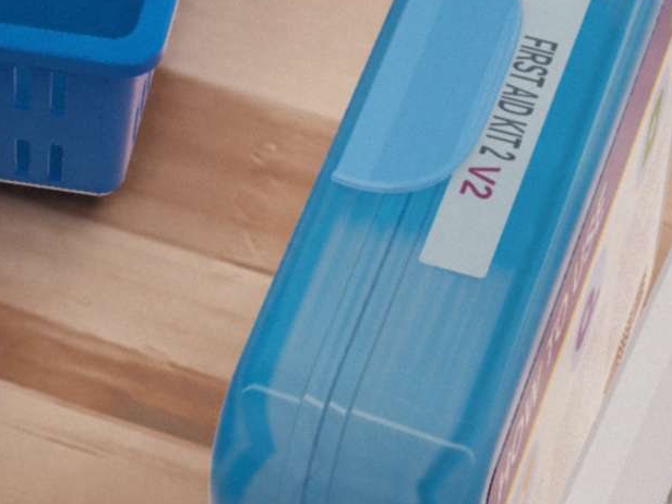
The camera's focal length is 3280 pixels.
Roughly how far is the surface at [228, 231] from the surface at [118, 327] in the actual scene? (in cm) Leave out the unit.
3.4
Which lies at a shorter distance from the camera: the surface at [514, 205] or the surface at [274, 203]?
surface at [514, 205]
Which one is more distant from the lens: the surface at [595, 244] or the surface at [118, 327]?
surface at [118, 327]
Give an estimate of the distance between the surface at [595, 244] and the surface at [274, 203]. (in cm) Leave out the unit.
15.3
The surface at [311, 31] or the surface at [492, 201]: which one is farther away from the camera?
surface at [311, 31]
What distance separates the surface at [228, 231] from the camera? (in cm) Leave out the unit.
68.7
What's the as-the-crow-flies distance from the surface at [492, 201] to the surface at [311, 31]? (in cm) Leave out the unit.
21.2
